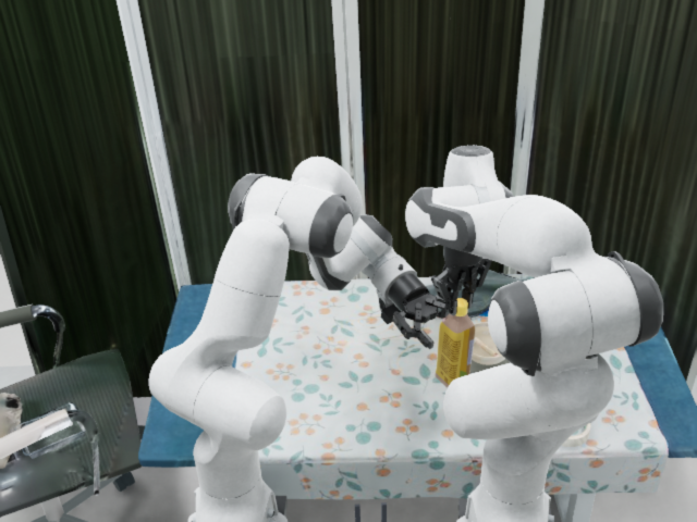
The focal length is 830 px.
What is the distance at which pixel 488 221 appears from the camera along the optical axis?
1.19 metres

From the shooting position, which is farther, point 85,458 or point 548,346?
point 85,458

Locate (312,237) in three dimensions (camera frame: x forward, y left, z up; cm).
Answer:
(134.5, 5.9, 3.8)

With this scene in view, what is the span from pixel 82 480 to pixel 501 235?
1.38 metres

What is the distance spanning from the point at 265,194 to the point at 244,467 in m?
0.46

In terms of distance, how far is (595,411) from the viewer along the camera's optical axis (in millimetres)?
1064

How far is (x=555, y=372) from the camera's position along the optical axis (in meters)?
1.06

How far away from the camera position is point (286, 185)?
1.38m

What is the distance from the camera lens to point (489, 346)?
193.1 cm

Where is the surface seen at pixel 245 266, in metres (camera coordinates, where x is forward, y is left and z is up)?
(1.293, 0.159, -0.009)

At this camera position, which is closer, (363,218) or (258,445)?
(258,445)

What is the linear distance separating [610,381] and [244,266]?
22.19 inches

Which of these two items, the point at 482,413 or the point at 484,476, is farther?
the point at 484,476

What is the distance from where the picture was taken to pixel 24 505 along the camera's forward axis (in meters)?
2.00

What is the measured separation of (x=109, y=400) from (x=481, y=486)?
3.928 feet

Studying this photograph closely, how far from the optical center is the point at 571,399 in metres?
1.06

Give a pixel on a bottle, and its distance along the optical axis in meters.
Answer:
(462, 327), 1.640 meters

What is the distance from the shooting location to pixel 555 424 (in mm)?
1124
